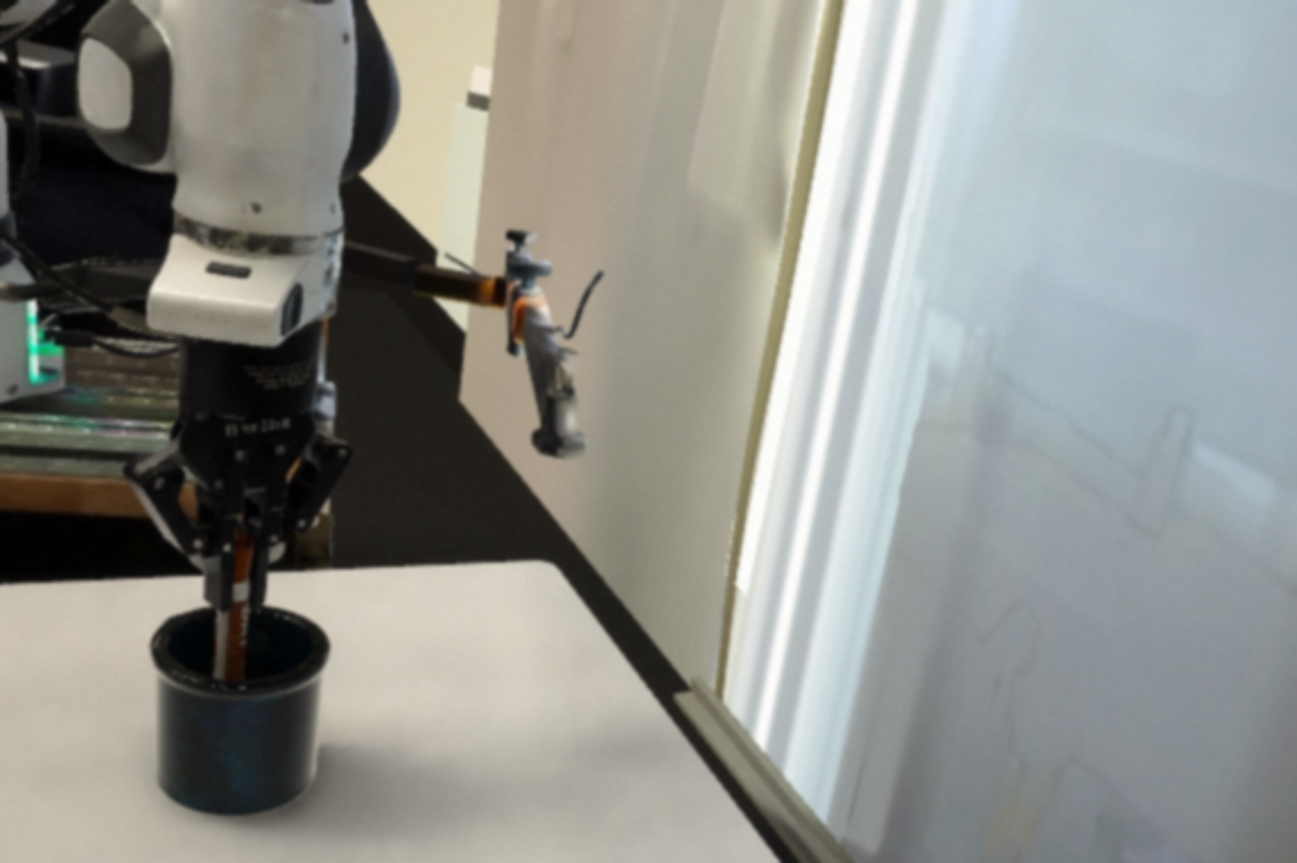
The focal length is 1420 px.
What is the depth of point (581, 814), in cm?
89.7
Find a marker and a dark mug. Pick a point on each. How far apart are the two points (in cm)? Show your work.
Marker: at (233, 635), depth ≈ 83.9 cm
Dark mug: at (249, 744), depth ≈ 82.5 cm
Gap across the image ≈ 6.3 cm
Depth gap = 83.9 - 82.5 = 1.4 cm
Distance = √(gap across the image² + depth gap²) = √(6.3² + 1.4²) = 6.5 cm
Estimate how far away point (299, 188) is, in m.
0.720
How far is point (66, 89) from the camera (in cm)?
139.3
